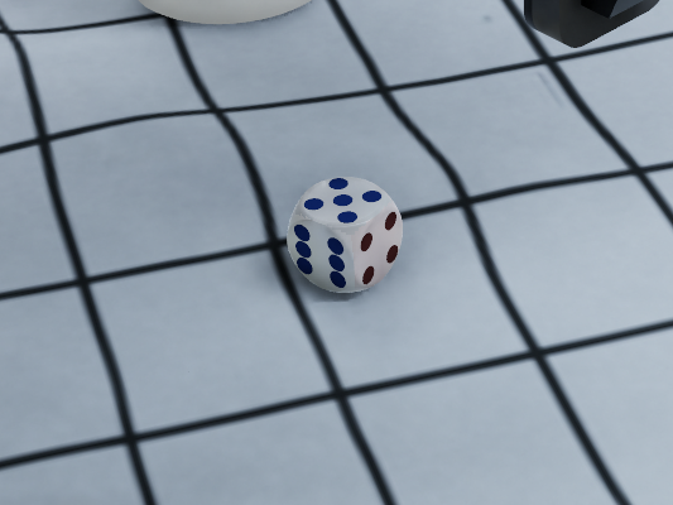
Give me the direct distance from the spot at x=418, y=210 to the white die seen at x=345, y=213. (in centimetres) Digits only.

3.0

If I'm looking through this camera, how far away is the white die seen at x=345, y=213, in centimetres? Digits only.

38.2

Relative to the camera, is the spot at x=52, y=477 nearer than the spot at x=418, y=210? Reply YES or NO.

YES

How much distance separates the camera from the spot at x=341, y=239, in centimetres? Digits only.

38.0

From the camera, how far is the spot at x=210, y=121, in centimetres? Digits only.

43.1

At what distance from the camera does the spot at x=254, y=211 appear, in centimetres? Digits only.

41.1

